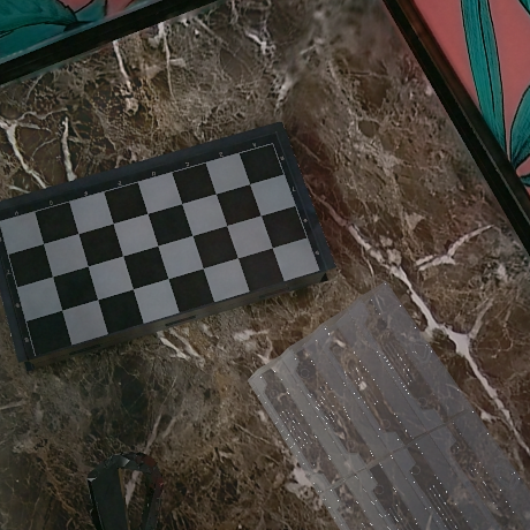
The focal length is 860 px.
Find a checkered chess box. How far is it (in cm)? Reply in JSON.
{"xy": [236, 232], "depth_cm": 65.3}
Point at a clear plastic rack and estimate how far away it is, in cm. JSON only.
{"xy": [354, 371], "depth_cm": 61.4}
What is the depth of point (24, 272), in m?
0.64
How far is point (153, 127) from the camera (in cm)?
71.7
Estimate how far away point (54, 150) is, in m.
0.71
